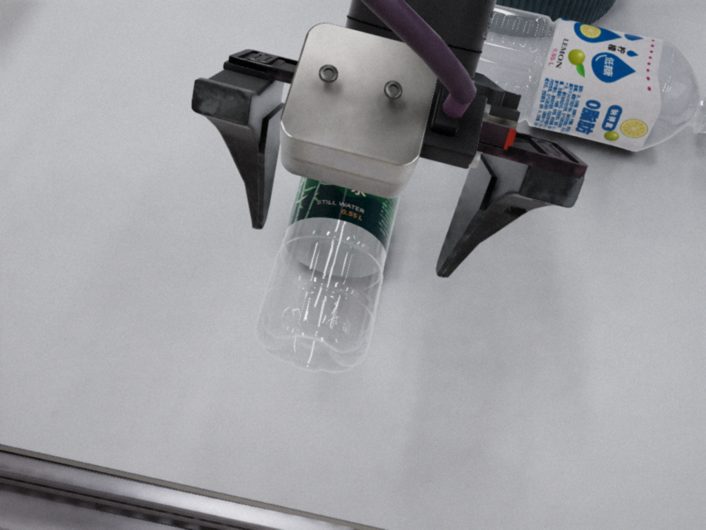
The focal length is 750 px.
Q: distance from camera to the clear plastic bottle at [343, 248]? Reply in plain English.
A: 41.3 cm or so.
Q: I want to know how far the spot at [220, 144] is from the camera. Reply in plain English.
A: The spot at [220, 144] sits about 53.7 cm away.
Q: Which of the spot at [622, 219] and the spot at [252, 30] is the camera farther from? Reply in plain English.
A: The spot at [252, 30], I'd say.
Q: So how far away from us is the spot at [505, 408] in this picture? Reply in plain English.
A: 43.2 cm or so.
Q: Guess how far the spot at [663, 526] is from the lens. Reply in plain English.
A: Roughly 39.7 cm from the viewpoint.
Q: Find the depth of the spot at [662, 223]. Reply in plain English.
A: Close to 50.2 cm.
